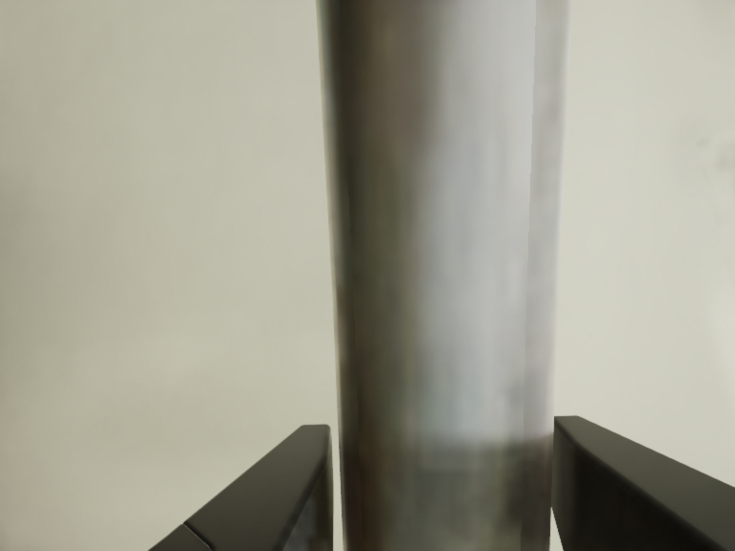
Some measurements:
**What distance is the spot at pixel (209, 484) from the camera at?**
About 10.0in.

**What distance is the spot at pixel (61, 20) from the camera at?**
About 8.5in.

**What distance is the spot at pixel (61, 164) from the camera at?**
About 8.8in.

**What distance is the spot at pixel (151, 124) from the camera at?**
About 8.9in.

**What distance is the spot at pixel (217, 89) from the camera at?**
About 8.9in.

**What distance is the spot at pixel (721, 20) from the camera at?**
About 9.5in.

